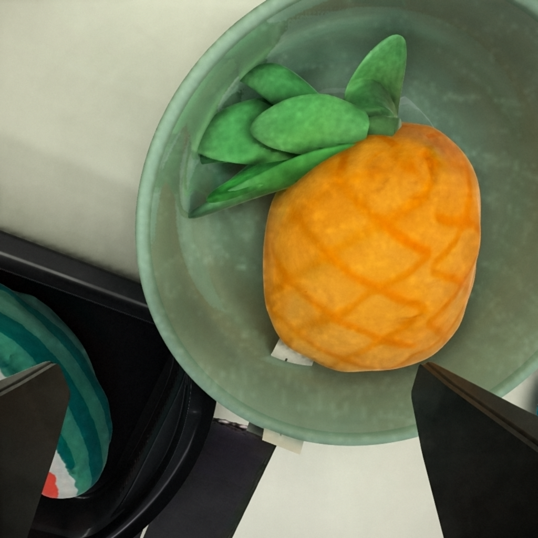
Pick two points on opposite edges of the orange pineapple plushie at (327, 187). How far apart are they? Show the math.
Physical size: about 12.1 cm
Opposite edges: (262, 63), (420, 361)
Size in pixels = sqrt((420 - 262)^2 + (361 - 63)^2) = 337 px
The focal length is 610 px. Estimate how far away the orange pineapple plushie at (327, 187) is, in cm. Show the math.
Depth = focal length * physical size / size in pixels = 610 * 12.1 / 337 = 21.9 cm
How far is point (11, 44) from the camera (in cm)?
24.5
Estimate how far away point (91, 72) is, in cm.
25.3
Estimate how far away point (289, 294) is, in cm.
22.2
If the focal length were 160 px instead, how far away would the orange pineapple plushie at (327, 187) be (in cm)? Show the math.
Depth = focal length * physical size / size in pixels = 160 * 12.1 / 337 = 5.7 cm
